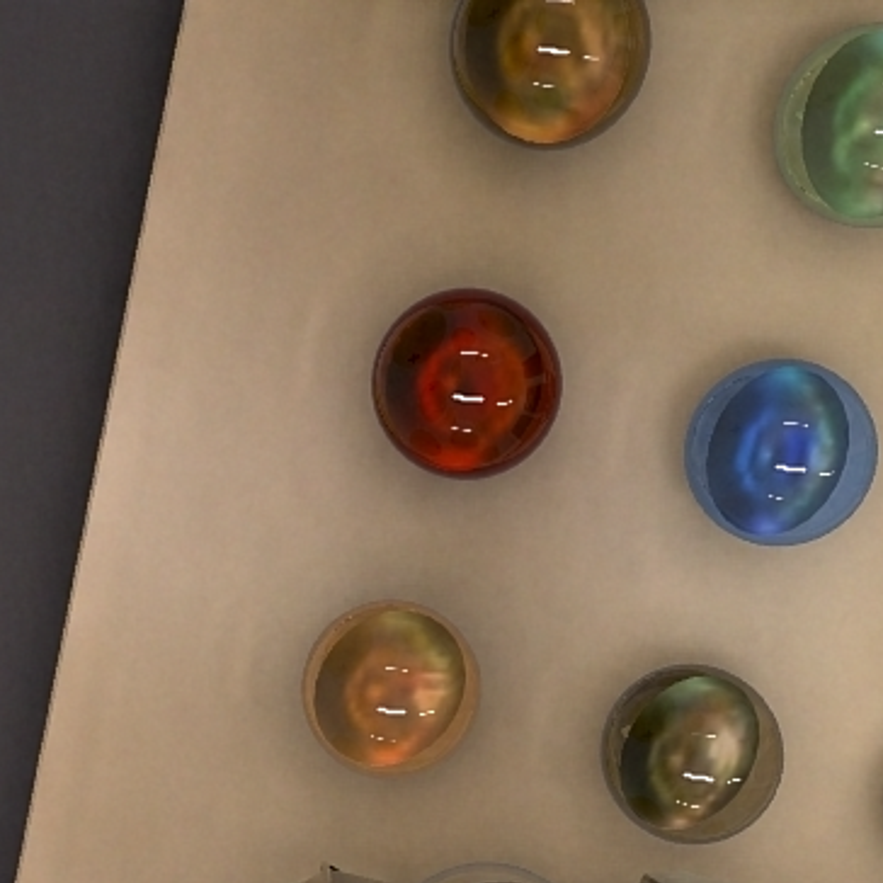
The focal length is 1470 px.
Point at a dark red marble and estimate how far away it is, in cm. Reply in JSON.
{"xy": [488, 367], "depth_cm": 10.2}
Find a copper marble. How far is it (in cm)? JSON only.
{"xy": [372, 714], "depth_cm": 10.8}
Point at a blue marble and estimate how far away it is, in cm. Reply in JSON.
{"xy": [821, 454], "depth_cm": 10.4}
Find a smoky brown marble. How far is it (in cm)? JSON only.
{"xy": [656, 733], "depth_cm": 11.1}
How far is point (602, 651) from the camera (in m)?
0.12
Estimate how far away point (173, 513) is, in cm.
11.6
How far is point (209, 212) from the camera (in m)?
0.11
